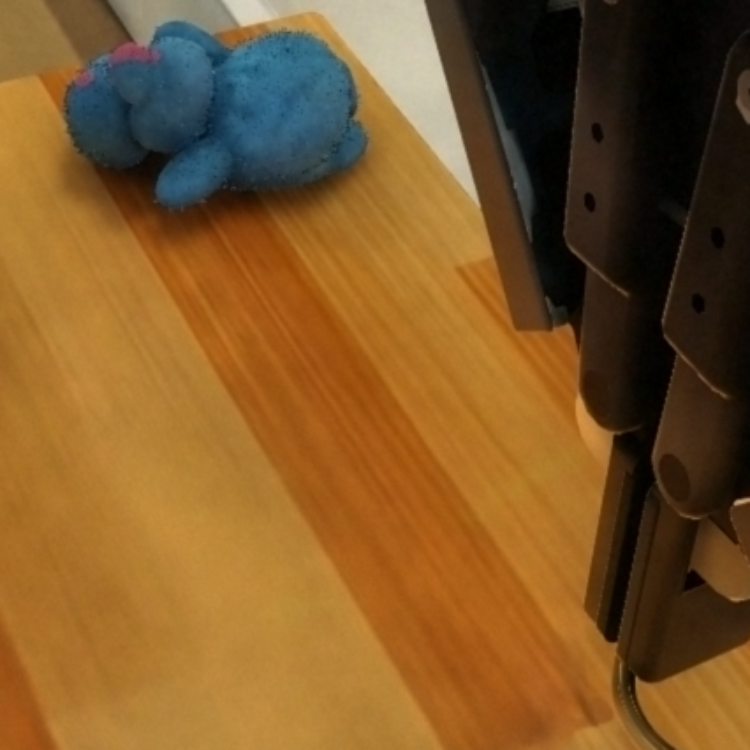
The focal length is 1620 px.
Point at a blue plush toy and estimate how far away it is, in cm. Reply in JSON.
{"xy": [169, 92], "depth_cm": 35.5}
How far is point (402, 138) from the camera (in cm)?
39.6
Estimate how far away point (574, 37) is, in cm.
22.0
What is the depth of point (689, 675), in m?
0.30
